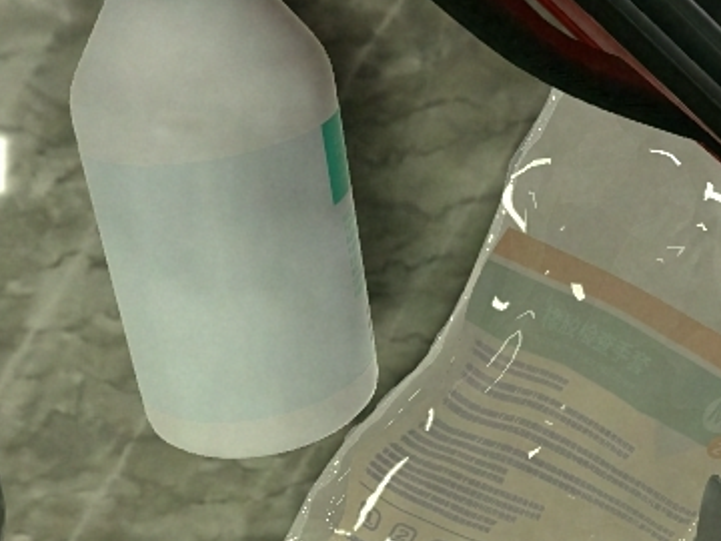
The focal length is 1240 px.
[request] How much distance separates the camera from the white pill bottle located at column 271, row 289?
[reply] 20.7 cm.
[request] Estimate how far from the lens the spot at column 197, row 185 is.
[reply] 19.8 cm.
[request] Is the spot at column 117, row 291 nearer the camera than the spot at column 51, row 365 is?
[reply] Yep.
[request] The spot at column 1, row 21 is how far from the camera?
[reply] 22.8 cm.
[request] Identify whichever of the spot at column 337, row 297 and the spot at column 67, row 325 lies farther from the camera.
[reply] The spot at column 67, row 325.
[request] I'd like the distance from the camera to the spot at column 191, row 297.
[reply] 20.6 cm.
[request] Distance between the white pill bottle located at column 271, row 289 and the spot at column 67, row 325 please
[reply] 6.4 cm.
